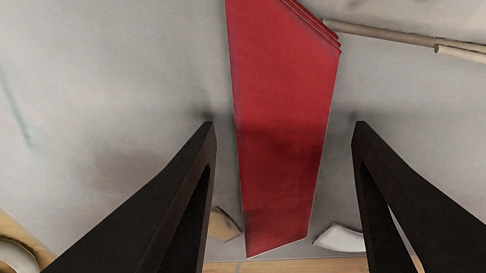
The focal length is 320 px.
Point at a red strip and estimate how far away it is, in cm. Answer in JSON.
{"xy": [276, 98], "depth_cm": 10.7}
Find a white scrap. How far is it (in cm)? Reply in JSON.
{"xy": [342, 238], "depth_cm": 19.0}
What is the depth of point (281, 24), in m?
0.089
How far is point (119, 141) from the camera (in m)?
0.139
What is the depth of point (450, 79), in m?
0.117
